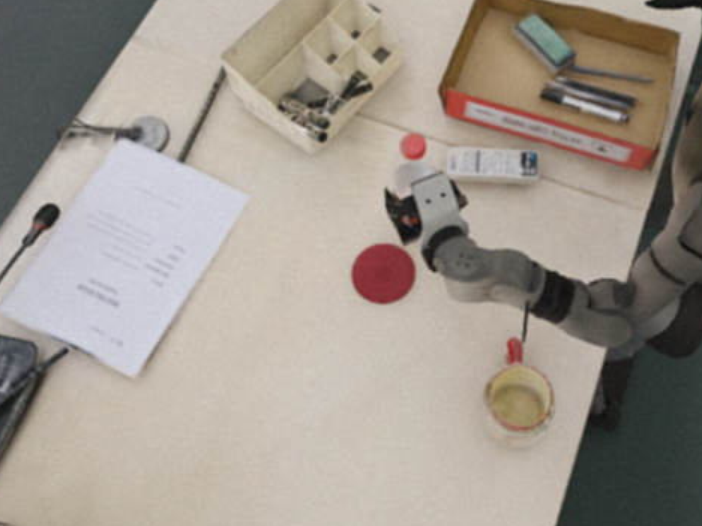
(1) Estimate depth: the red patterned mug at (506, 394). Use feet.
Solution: The red patterned mug at (506, 394) appears at a camera distance of 3.9 ft.
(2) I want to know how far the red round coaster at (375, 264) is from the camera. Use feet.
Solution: The range from the camera to the red round coaster at (375, 264) is 4.2 ft.
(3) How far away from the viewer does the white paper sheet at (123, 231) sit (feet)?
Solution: The white paper sheet at (123, 231) appears at a camera distance of 4.3 ft.
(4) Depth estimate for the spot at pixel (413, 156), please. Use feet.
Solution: The range from the camera to the spot at pixel (413, 156) is 3.6 ft.
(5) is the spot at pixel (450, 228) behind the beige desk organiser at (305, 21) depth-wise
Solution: no
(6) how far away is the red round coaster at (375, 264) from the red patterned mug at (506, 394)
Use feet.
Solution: From the red patterned mug at (506, 394) to the red round coaster at (375, 264) it is 0.8 ft.
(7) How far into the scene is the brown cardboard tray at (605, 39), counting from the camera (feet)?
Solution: The brown cardboard tray at (605, 39) has a depth from the camera of 4.6 ft.
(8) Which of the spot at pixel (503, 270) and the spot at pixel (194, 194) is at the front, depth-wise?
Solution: Of the spot at pixel (503, 270) and the spot at pixel (194, 194), the camera is closer to the spot at pixel (503, 270).
